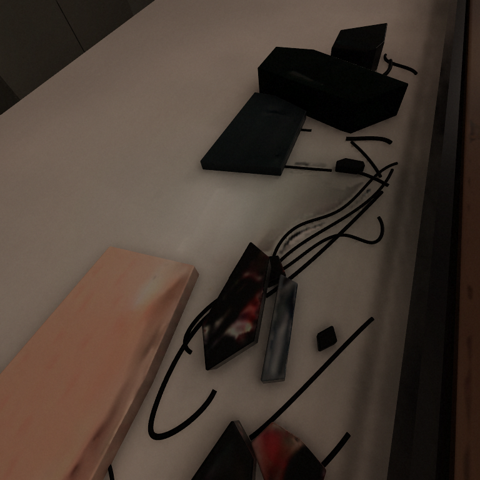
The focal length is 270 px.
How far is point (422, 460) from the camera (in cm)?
12.6
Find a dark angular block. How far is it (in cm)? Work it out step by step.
Location: (227, 320)
Edge pixels: (208, 370), (270, 263)
Size in pixels = √((270 - 208)² + (370 - 263)²) = 124 px
Physical size ≈ 10.7 cm
Depth = focal length × physical size / size in pixels = 270 × 10.7 / 124 = 23.3 cm
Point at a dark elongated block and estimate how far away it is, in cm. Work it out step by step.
Location: (310, 72)
Edge pixels: (259, 65), (396, 114)
Size in pixels = √((396 - 259)² + (114 - 65)²) = 145 px
Physical size ≈ 23.0 cm
Depth = focal length × physical size / size in pixels = 270 × 23.0 / 145 = 42.8 cm
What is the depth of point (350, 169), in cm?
35.5
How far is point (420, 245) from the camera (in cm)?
20.8
